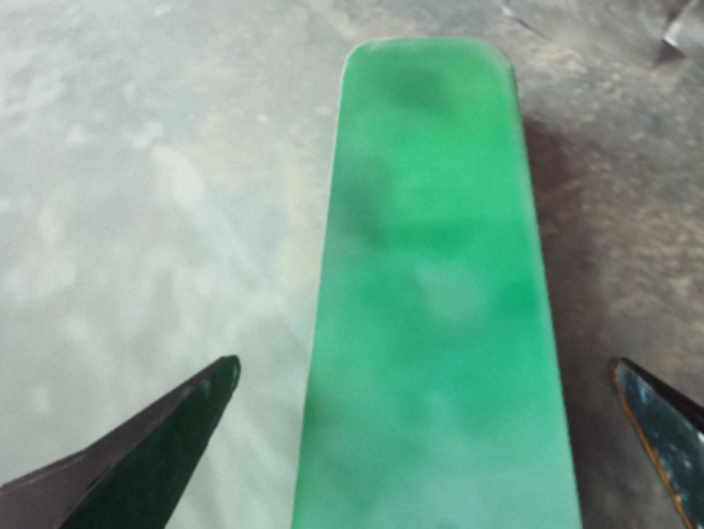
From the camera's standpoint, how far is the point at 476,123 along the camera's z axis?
9.4 cm

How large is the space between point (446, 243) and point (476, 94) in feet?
0.162

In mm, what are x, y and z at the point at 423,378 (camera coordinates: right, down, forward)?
(18, 25, 81)

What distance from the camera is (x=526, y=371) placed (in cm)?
7.6

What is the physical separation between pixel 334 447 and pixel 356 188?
6.1cm

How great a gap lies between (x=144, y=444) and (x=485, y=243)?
0.075m

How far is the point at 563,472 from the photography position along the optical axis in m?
0.071

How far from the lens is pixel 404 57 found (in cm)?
10.5

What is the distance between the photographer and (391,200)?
93 millimetres

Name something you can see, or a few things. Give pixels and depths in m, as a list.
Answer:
- long green box (443, 499): 0.075 m

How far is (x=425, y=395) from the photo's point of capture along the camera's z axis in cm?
8.0

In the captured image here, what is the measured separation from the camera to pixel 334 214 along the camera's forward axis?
3.76 inches

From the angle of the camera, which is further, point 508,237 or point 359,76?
point 359,76

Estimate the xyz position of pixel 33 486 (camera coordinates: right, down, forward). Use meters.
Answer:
(-0.038, 0.027, 0.058)

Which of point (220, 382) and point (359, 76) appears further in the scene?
point (359, 76)

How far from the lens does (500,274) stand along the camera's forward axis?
3.24 inches

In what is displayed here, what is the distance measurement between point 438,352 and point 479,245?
0.028 m
